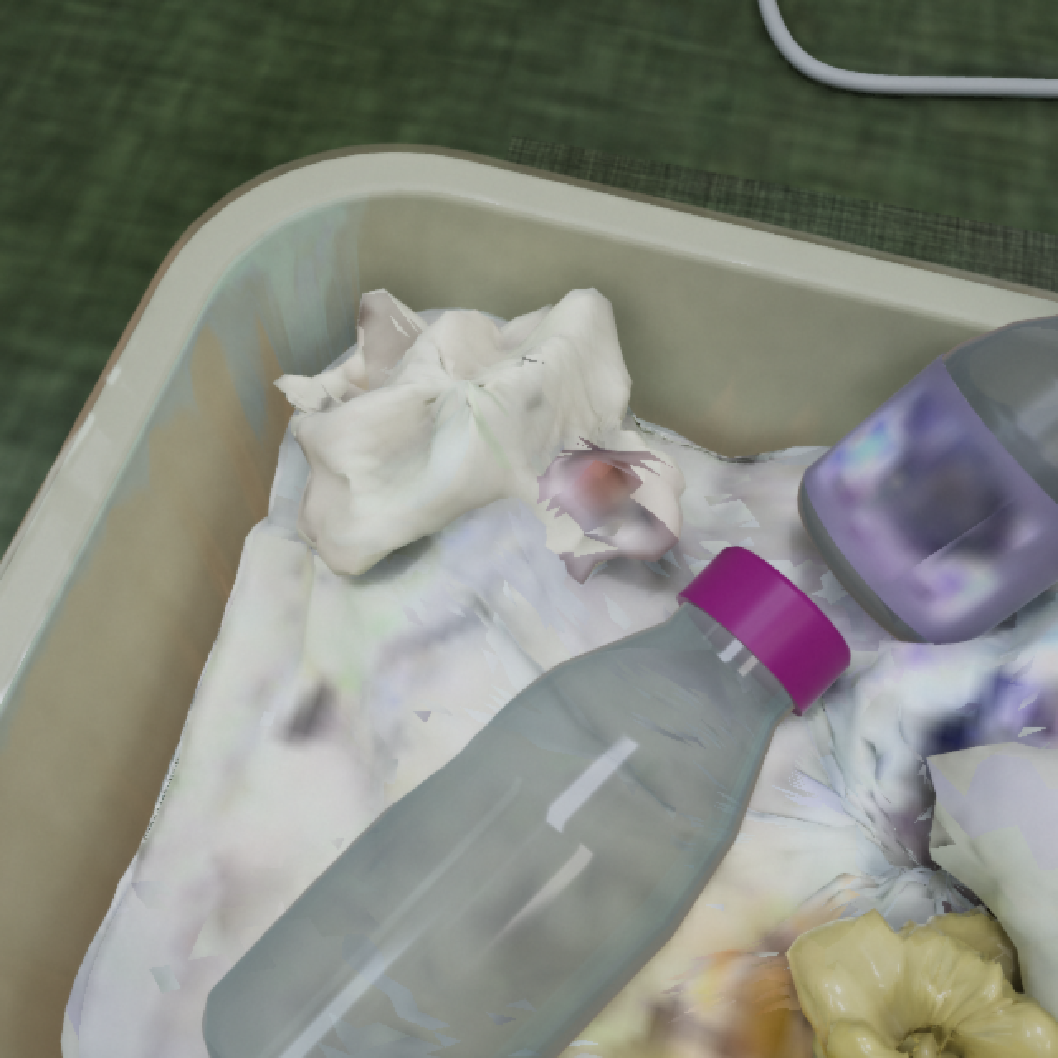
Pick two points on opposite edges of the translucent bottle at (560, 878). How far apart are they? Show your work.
True size ≈ 5.3 cm
Endpoints: (445, 764), (646, 964)
Size in pixels = sqrt((646 - 445)^2 + (964 - 764)^2) = 284 px
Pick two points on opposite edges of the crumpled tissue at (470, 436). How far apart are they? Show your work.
True size ≈ 7.5 cm
Endpoints: (294, 438), (639, 436)
Size in pixels = sqrt((639 - 294)^2 + (438 - 436)^2) = 345 px
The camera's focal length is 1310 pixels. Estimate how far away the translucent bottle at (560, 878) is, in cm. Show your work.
Distance = focal length * true size / size in pixels = 1310 * 5.3 / 284 = 24.4 cm
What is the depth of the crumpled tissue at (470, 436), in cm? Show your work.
Distance = focal length * true size / size in pixels = 1310 * 7.5 / 345 = 28.5 cm
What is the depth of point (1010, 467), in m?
0.248
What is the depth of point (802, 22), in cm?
83.5
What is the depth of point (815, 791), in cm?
26.4
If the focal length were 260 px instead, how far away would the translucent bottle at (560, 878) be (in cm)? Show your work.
Distance = focal length * true size / size in pixels = 260 * 5.3 / 284 = 4.9 cm
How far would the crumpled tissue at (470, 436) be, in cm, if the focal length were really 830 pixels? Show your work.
Distance = focal length * true size / size in pixels = 830 * 7.5 / 345 = 18.0 cm
